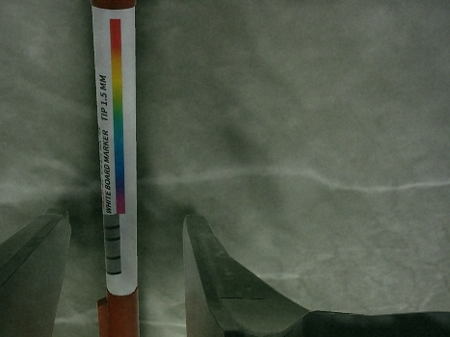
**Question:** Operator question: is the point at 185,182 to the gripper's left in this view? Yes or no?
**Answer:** no

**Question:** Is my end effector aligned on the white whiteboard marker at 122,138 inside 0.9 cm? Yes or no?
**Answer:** no

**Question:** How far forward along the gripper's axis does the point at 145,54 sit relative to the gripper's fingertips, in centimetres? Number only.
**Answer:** 2.2

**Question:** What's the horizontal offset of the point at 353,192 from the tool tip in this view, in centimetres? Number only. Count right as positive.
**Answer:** 7.2

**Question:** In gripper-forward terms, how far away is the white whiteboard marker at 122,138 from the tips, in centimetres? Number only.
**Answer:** 0.6

